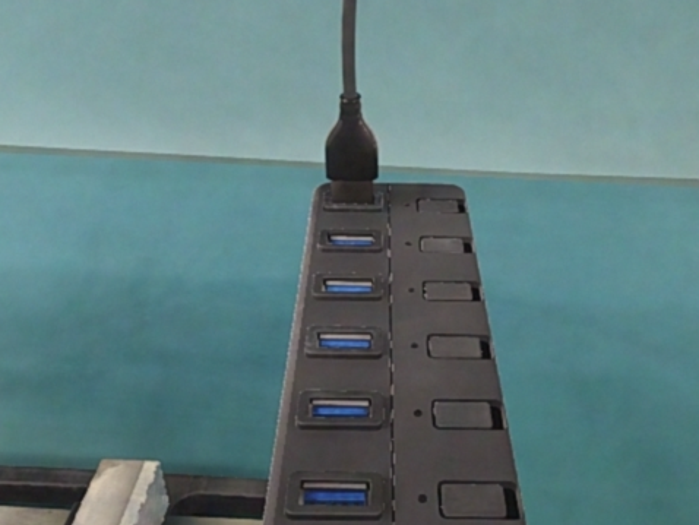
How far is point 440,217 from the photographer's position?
211 mm

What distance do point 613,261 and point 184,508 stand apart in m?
0.265

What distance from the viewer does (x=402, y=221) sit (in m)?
0.209

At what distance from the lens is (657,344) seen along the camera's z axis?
35.0 centimetres

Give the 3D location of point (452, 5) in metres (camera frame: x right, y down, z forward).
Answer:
(0.062, -0.154, 0.449)

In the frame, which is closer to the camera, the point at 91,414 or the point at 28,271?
the point at 91,414

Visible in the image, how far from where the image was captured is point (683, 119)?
1.525ft

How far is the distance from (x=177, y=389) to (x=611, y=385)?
19.4cm

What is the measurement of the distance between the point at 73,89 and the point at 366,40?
197 millimetres

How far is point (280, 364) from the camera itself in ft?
1.120

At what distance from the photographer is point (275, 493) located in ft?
0.434

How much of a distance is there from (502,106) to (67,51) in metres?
0.282

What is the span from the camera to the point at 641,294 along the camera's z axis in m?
0.382

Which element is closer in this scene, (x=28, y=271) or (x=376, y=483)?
(x=376, y=483)

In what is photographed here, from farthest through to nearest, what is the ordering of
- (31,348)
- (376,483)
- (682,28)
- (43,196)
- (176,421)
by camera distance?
(43,196) → (682,28) → (31,348) → (176,421) → (376,483)

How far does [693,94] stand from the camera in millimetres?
458

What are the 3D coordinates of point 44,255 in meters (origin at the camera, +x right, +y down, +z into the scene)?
(-0.168, -0.004, 0.417)
